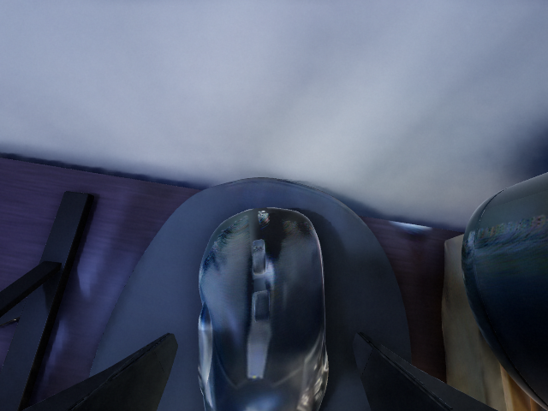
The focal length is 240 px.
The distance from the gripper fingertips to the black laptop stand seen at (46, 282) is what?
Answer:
137 millimetres
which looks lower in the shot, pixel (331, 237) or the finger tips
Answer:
the finger tips
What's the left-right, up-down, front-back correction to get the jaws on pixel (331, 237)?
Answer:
right 42 millimetres, up 11 millimetres, forward 55 millimetres
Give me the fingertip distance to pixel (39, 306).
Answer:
136 millimetres
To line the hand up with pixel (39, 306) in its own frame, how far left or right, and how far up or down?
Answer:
left 133 millimetres, down 15 millimetres
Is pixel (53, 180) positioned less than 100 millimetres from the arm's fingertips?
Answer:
no
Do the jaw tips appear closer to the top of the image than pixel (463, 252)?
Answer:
no
